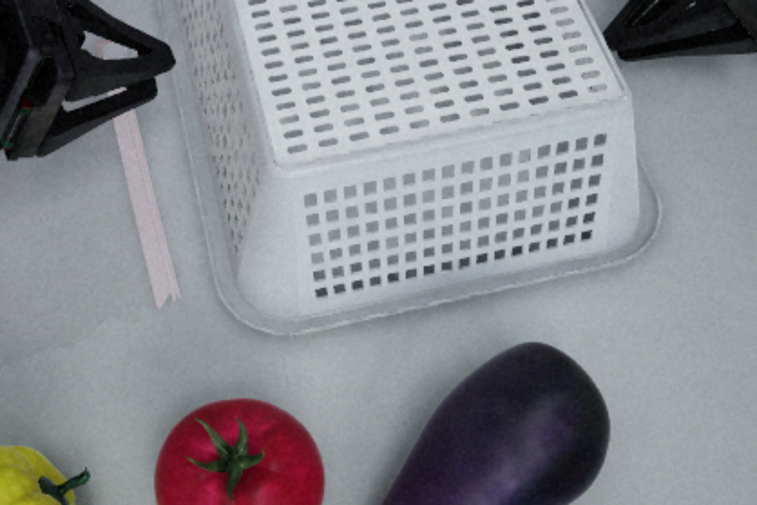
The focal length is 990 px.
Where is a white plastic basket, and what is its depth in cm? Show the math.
Position in the image: (631, 203)
Endpoints: (191, 175), (628, 86)
Span in the image = √((628 - 191)² + (175 - 86)²) = 446 px
True span ≈ 26.2 cm
Depth = focal length · true span / span in the image = 990 · 26.2 / 446 = 58.2 cm
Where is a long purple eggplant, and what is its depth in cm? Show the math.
Position in the image: (533, 435)
Endpoints: (420, 431), (610, 431)
Span in the image = 610 - 420 = 190 px
True span ≈ 8.8 cm
Depth = focal length · true span / span in the image = 990 · 8.8 / 190 = 45.9 cm
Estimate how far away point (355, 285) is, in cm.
57.1
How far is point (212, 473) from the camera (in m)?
0.454
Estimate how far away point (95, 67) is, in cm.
49.0
